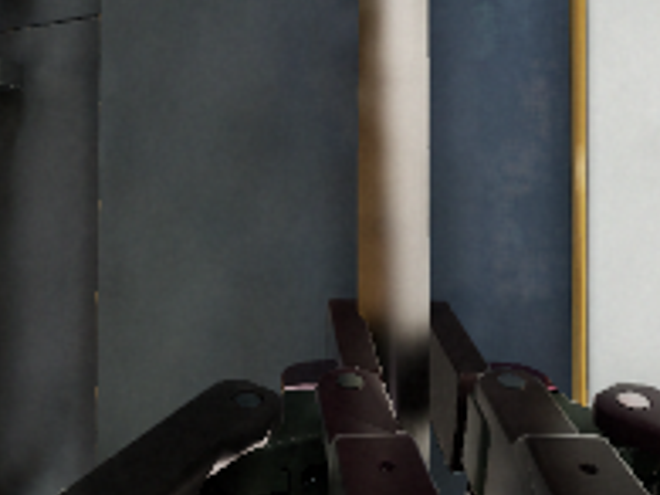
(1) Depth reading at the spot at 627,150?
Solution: 15.9 cm
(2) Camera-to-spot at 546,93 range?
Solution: 17.2 cm
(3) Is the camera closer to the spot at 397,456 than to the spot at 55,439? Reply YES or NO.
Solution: YES
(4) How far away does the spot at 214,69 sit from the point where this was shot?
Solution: 20.6 cm
